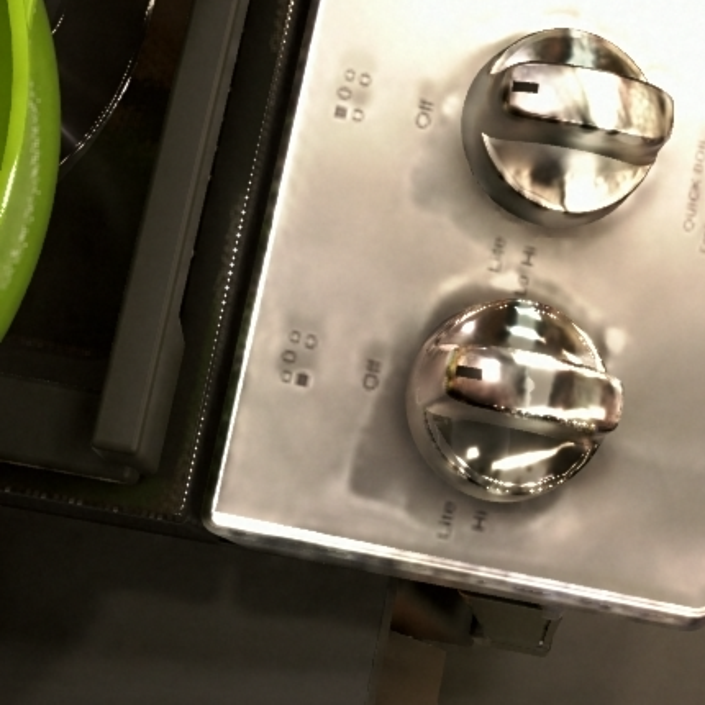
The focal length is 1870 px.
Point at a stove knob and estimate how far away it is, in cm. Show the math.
Position in the image: (554, 89)
Edge pixels: (492, 198), (629, 55)
Span in the image = √((629 - 492)² + (198 - 55)²) = 198 px
Real span ≈ 5.1 cm
Distance from the camera = focal length × real span / span in the image = 1870 × 5.1 / 198 = 48.2 cm
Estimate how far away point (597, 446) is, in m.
0.463
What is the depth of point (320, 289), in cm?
46.7
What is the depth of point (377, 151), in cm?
47.6
